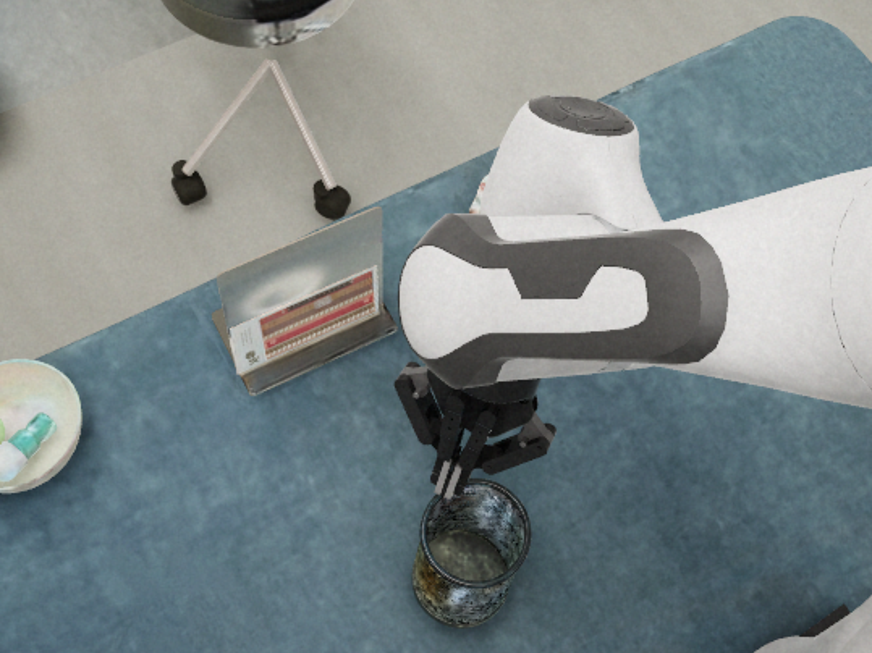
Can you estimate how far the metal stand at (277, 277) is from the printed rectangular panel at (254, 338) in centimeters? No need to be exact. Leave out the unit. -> 9
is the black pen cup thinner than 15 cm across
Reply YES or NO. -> YES
